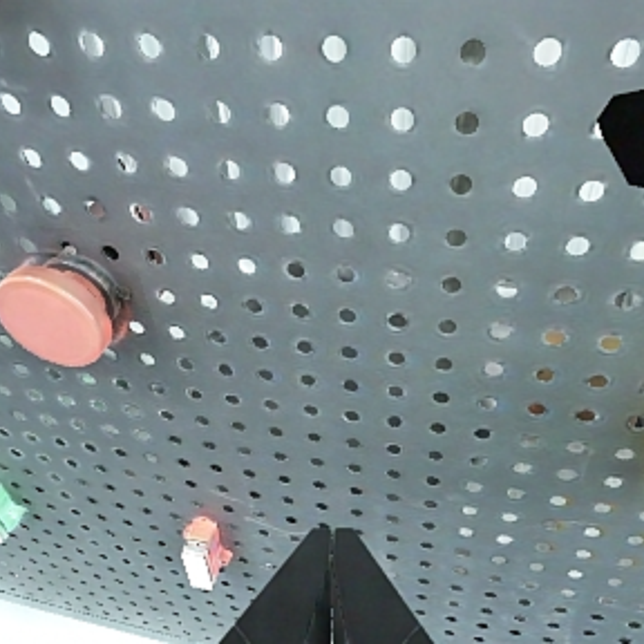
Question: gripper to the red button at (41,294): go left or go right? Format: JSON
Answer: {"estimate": "left"}

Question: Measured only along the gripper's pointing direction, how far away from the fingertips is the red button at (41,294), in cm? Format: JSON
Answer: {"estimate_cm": 7.5}

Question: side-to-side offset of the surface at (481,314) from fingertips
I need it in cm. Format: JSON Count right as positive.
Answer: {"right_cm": 4.4}

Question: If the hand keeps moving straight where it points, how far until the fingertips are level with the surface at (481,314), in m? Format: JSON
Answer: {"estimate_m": 0.068}

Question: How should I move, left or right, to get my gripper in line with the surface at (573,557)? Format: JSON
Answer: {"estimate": "right"}

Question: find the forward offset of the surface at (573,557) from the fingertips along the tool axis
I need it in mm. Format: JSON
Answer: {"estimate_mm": 106}

